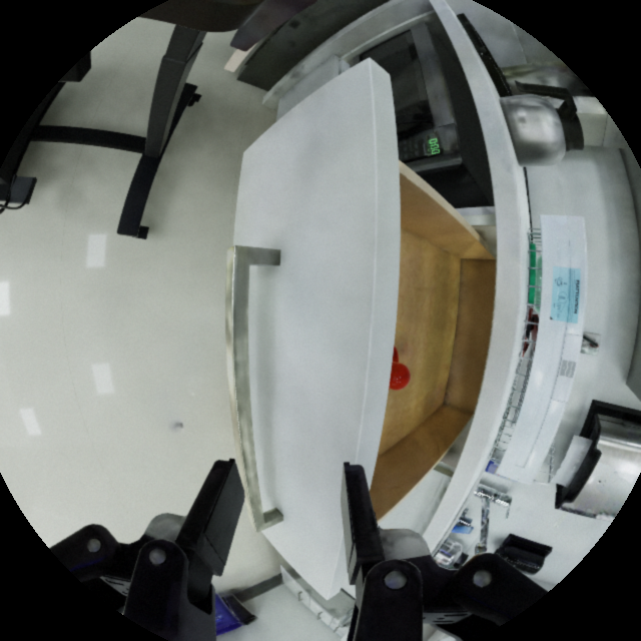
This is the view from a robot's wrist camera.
In terms of distance from the camera, by what margin does the white panel at x=301, y=591 exceed the white wire dish rack at x=559, y=267?
[1] 0.167m [2] 0.633m [3] 0.325m
2
In terms of distance from the camera, by what margin does the steel coffee carafe at x=529, y=148 exceed point x=203, y=507?
[1] 0.212m [2] 0.318m [3] 0.141m
1
In terms of distance from the camera, by what margin does point x=148, y=292 exceed point x=353, y=277?
[1] 0.192m [2] 0.390m [3] 0.274m [4] 0.556m
4
In terms of distance from the camera, by what margin does point x=132, y=454 exceed point x=400, y=128?
[1] 0.233m [2] 0.442m
1
Depth reading at point x=125, y=244?
[1] 1.085m [2] 2.037m [3] 0.578m
3
Depth reading at point x=554, y=388?
[1] 0.141m [2] 0.297m
2
